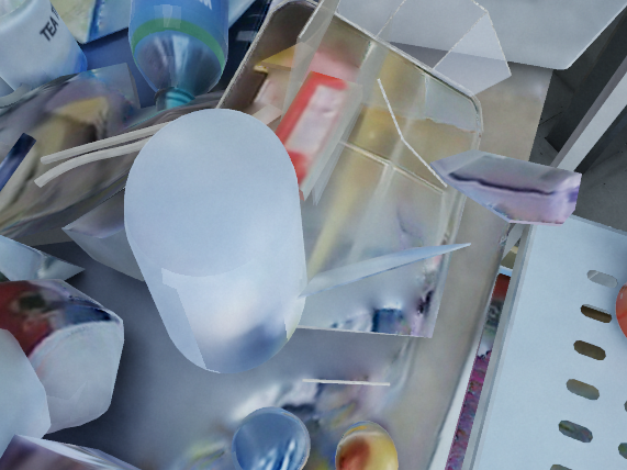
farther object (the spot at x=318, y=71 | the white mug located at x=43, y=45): The white mug located at x=43, y=45
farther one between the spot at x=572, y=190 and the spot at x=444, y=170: The spot at x=444, y=170
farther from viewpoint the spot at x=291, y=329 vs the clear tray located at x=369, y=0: The clear tray located at x=369, y=0
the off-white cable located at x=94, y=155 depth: 314 mm
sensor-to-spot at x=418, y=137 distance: 363 mm
